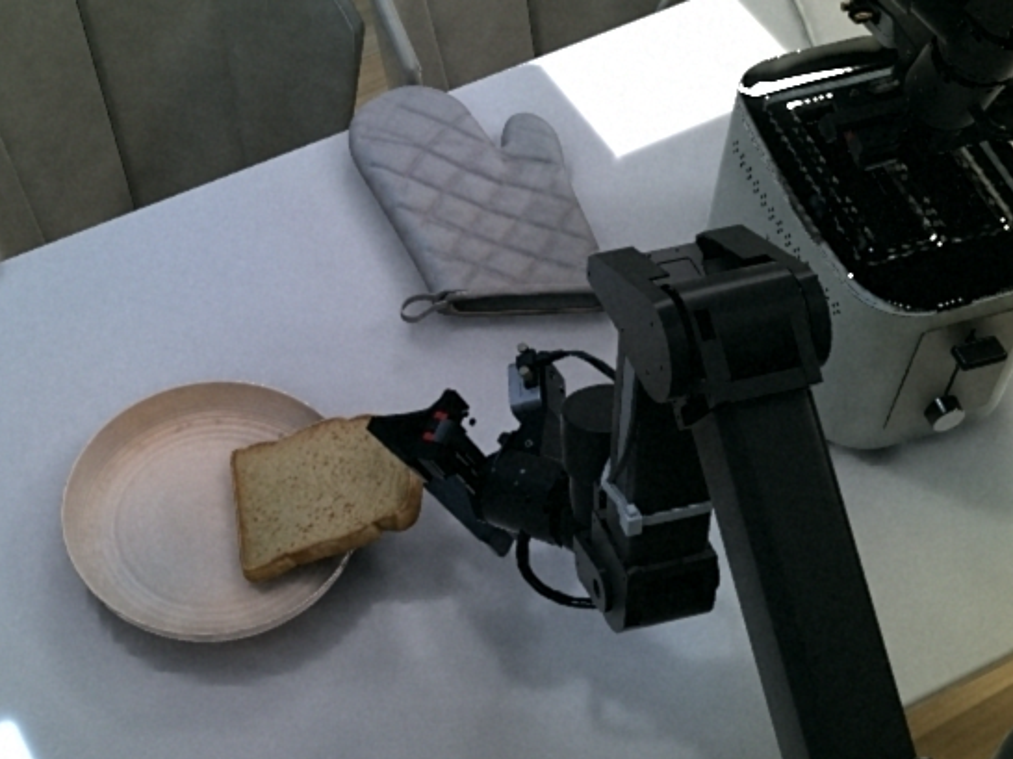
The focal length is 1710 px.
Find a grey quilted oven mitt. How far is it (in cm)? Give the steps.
Location: (407, 138)
Endpoints: (395, 231), (569, 178)
Apparent size = √((569 - 395)² + (231 - 178)²) = 182 px
Actual size ≈ 15.7 cm
Depth = focal length × actual size / apparent size = 1710 × 15.7 / 182 = 147.5 cm
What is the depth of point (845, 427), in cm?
131.5
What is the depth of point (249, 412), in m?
1.361
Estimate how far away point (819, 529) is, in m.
0.825
